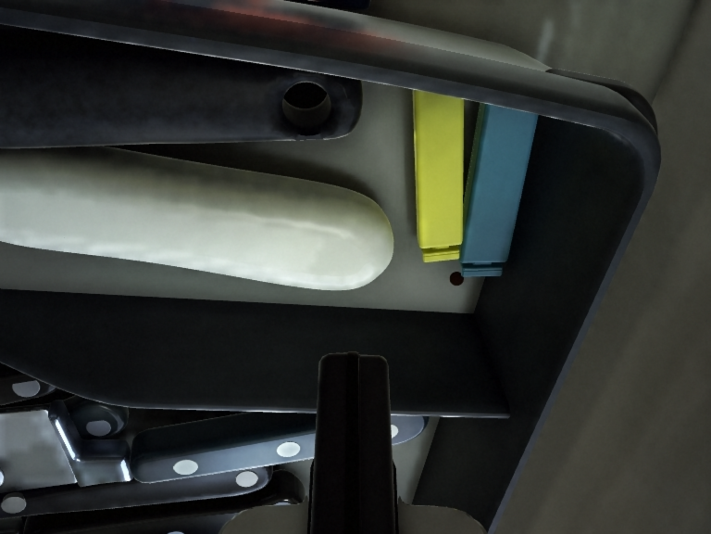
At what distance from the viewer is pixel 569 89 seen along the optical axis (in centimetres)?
16.8

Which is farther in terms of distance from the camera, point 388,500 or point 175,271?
point 175,271

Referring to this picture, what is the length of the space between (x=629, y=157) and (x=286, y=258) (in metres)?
0.090

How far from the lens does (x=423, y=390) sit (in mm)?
238

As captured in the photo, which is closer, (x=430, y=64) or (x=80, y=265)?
(x=430, y=64)

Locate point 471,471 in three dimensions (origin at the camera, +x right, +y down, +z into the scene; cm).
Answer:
(3.8, 6.8, 26.6)

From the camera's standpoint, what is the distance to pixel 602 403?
25.1 cm

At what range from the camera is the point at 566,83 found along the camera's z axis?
171 millimetres

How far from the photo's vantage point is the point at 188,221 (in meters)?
0.203

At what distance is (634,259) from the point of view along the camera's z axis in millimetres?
239

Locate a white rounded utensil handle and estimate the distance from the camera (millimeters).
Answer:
(95, 215), 198 millimeters

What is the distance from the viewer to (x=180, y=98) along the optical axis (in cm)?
18.2

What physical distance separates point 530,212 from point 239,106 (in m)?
0.088

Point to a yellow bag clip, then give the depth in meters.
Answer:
(446, 140), 0.207 meters

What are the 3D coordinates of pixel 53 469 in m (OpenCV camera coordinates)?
(-0.099, 0.066, 0.263)

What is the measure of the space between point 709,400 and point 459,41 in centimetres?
11.0

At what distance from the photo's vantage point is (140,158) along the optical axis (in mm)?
199

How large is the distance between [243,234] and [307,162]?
0.028 meters

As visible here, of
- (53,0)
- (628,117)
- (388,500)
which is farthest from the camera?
(628,117)
